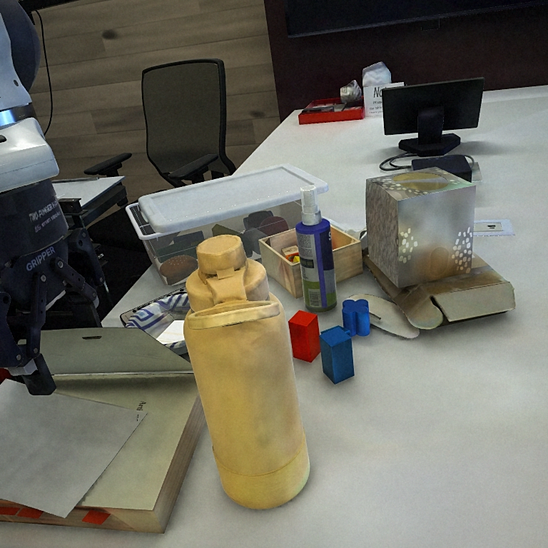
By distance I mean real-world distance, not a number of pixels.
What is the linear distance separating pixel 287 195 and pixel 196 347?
0.556 m

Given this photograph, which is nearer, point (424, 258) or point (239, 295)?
point (239, 295)

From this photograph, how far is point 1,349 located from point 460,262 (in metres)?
0.580

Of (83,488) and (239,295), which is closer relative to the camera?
(239,295)

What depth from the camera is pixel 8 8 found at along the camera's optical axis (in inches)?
16.98

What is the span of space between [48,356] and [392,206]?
0.456 m

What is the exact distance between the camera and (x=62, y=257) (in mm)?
444

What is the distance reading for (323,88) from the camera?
2207 mm

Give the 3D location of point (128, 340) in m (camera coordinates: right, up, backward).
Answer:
(-0.141, -0.064, -0.500)

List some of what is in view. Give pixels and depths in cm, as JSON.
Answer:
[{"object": "chair", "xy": [187, 125], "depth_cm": 227.2}, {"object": "black screen", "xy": [414, 110], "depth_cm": 141.2}, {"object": "tissue box", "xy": [402, 211], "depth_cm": 66.5}, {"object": "red block", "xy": [306, 351], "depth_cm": 67.9}, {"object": "white bin lid", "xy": [214, 198], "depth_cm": 97.6}]

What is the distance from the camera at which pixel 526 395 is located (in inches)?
22.70

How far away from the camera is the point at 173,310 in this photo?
2.686 ft

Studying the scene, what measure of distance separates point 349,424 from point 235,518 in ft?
0.531

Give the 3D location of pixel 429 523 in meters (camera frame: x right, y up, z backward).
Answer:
(0.139, -0.223, -0.459)

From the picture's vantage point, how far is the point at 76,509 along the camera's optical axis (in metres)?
0.488

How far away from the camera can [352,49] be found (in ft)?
6.904

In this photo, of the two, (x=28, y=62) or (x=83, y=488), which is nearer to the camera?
(x=28, y=62)

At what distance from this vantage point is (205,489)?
526mm
